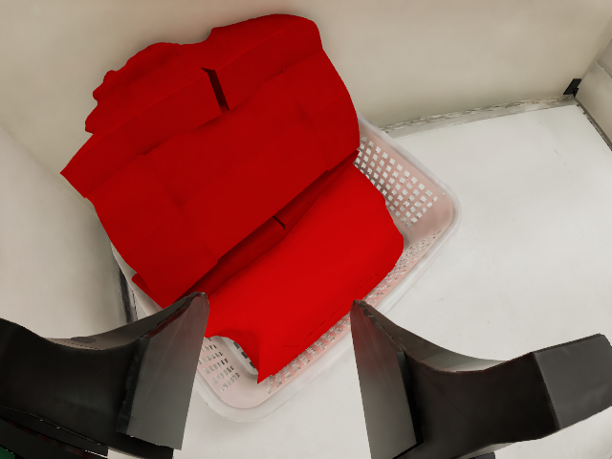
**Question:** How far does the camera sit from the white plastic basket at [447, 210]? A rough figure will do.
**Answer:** 34 centimetres.

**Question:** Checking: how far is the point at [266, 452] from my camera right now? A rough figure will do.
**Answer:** 31 centimetres.

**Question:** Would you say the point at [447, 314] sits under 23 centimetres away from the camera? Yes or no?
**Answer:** No.

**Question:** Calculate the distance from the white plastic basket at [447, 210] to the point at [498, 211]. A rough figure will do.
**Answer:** 19 centimetres.

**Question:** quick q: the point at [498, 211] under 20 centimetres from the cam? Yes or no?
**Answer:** No.

